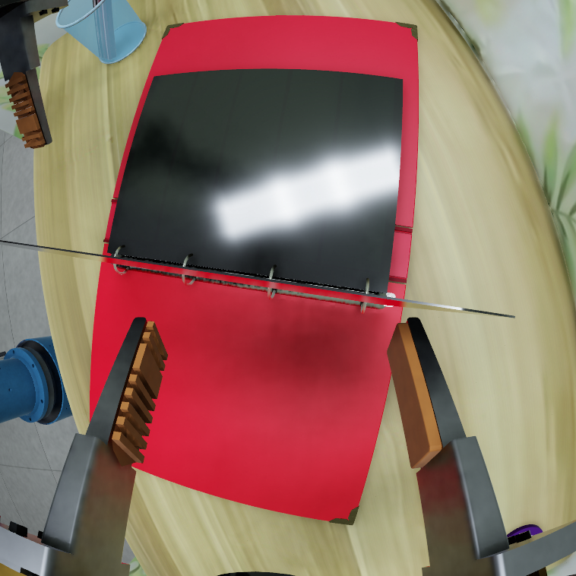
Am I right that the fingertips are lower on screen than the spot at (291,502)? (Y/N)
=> N.
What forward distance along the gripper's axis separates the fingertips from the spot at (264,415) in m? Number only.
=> 0.084
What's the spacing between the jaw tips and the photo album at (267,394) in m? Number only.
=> 0.230
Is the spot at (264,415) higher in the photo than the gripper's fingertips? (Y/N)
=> N.
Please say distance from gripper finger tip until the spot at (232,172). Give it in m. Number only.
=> 0.247
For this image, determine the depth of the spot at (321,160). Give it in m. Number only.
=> 0.293
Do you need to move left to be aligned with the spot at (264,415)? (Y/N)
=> Y.
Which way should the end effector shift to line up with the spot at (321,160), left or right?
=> right
